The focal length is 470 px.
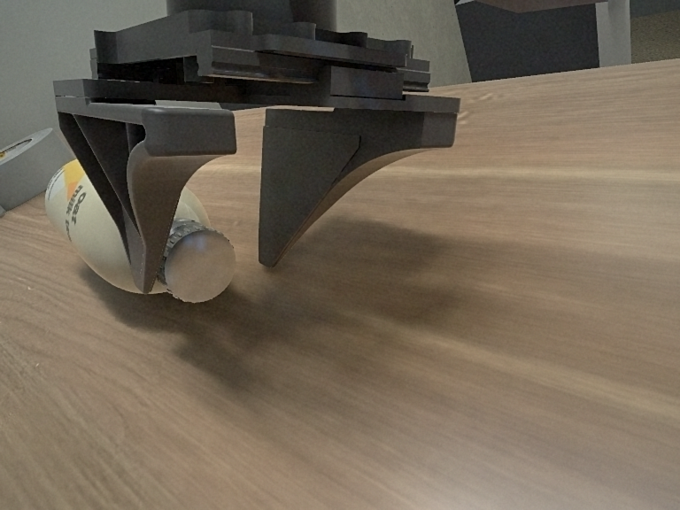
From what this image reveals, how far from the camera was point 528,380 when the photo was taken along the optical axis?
0.143m

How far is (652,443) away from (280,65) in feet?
0.441

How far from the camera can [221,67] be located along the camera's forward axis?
0.116 m

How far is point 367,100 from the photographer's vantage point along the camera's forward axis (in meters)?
0.138

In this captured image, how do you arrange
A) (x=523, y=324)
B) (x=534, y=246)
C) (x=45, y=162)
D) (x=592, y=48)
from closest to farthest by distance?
1. (x=523, y=324)
2. (x=534, y=246)
3. (x=592, y=48)
4. (x=45, y=162)

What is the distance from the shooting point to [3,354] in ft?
0.936

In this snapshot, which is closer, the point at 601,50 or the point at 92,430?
the point at 92,430

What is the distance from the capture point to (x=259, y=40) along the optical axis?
0.118m

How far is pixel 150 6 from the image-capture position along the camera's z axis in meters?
1.192

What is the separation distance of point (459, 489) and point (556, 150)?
17.1cm

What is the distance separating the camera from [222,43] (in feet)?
0.375

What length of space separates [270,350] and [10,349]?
19.4 cm

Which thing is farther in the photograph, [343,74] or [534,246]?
[534,246]

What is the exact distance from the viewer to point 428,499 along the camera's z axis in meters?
0.127

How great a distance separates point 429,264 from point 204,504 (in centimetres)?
12.2

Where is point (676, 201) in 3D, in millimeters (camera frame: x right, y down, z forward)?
(125, -20, 176)

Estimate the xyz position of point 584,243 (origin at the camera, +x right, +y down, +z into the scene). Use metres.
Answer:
(0.091, -0.004, 0.177)

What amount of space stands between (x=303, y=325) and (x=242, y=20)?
0.400 ft

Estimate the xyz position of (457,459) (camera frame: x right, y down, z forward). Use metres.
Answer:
(0.033, 0.057, 0.133)

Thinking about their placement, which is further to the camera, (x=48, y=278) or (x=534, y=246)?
(x=48, y=278)

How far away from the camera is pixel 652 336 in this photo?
0.139m

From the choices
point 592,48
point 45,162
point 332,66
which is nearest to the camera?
point 332,66
